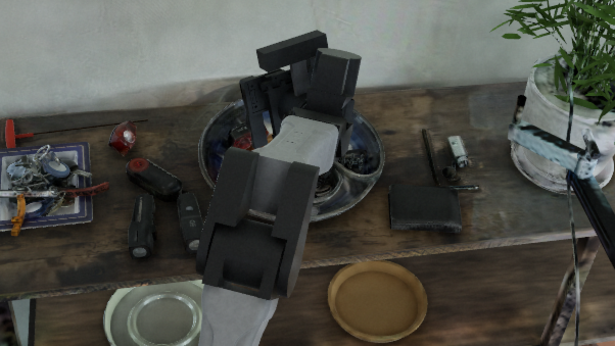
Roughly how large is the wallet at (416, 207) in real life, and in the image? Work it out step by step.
Real size ≈ 10.7 cm
Edge pixels: (388, 206), (460, 210)
Size in pixels = √((460 − 388)² + (210 − 206)²) = 72 px
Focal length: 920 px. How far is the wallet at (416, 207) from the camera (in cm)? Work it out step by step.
Depth = focal length × real size ÷ size in pixels = 920 × 10.7 ÷ 72 = 136.7 cm
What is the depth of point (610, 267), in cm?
178.1
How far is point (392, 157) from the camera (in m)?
1.471
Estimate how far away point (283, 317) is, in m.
1.621
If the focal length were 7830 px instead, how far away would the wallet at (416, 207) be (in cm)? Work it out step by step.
Depth = focal length × real size ÷ size in pixels = 7830 × 10.7 ÷ 72 = 1163.6 cm
